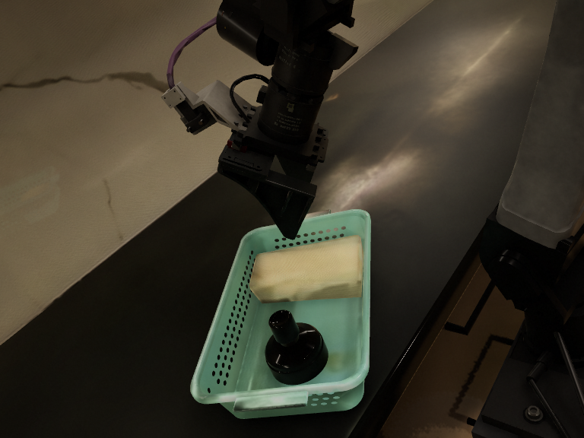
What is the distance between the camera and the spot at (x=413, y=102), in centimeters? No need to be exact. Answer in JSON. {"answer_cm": 103}
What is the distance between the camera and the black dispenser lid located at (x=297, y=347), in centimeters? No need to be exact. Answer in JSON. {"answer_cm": 53}
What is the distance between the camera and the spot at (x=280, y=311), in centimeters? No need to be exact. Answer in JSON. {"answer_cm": 53}
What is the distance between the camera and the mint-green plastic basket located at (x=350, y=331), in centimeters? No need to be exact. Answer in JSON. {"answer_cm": 56}
